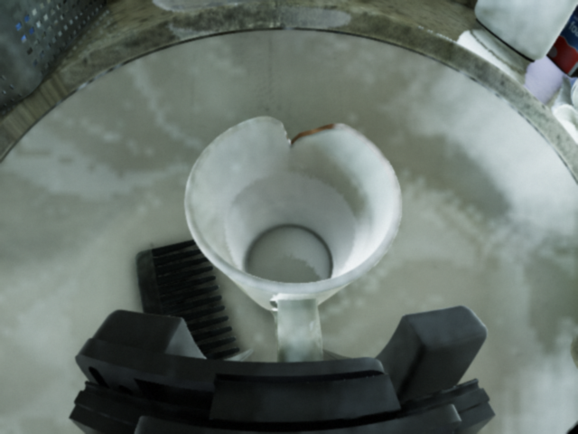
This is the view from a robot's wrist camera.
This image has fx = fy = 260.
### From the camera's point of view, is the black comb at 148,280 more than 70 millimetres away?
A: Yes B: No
A

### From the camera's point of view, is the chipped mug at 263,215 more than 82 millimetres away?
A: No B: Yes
B

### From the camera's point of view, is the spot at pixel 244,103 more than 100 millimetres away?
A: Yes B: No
A

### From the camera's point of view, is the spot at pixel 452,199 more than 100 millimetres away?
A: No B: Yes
B

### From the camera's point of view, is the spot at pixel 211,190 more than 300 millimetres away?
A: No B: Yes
A

